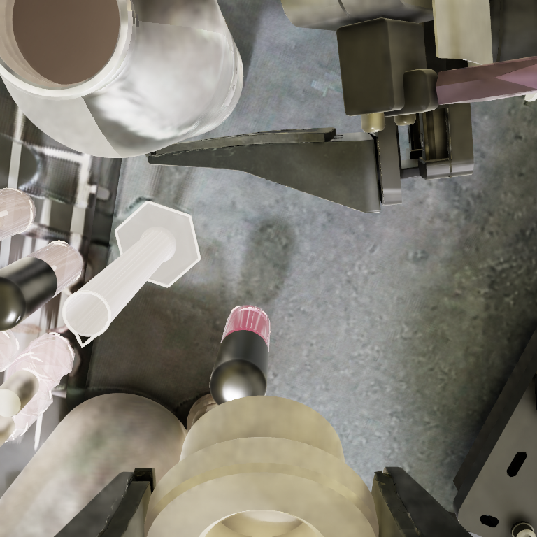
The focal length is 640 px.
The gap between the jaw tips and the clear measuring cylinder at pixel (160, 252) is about twenty-three centimetres.
